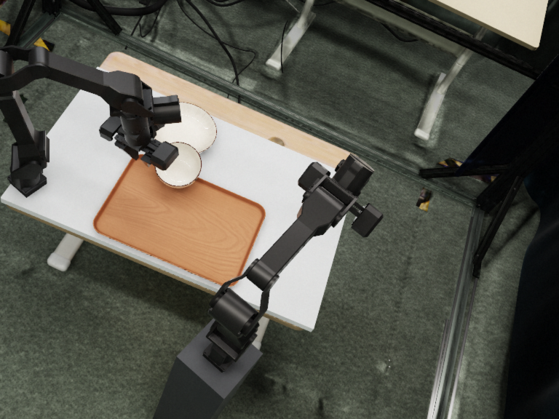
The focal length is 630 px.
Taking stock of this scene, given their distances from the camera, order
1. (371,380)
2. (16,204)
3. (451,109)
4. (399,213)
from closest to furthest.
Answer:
(16,204) → (371,380) → (399,213) → (451,109)

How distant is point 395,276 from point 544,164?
2.811 feet

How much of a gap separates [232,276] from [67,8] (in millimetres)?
1722

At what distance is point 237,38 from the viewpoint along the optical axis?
2.91m

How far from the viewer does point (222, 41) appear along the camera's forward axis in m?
2.87

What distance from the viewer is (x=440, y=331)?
2369 mm

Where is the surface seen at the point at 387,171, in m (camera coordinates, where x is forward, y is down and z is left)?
(2.726, -0.166, -0.469)

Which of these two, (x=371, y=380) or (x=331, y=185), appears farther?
(x=371, y=380)

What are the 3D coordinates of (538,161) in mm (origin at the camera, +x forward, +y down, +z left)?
(2397, -185, -988)

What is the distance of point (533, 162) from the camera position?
7.900 feet

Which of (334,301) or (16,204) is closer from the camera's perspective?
(16,204)

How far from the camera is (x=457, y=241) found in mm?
2623

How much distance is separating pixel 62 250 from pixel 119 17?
1.20m

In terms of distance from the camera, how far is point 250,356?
1.43 m

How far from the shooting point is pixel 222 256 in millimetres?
1541

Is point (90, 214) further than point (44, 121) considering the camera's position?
No

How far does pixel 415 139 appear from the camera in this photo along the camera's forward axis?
2.88m

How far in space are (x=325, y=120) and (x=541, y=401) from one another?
55.86 inches

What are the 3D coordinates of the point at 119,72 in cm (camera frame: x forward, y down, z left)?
(128.0, -28.0, 32.7)

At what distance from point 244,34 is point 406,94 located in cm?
82.5

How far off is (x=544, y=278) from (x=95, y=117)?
1733 millimetres

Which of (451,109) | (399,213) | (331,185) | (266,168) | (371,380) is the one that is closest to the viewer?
(331,185)

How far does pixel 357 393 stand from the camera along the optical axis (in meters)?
2.15
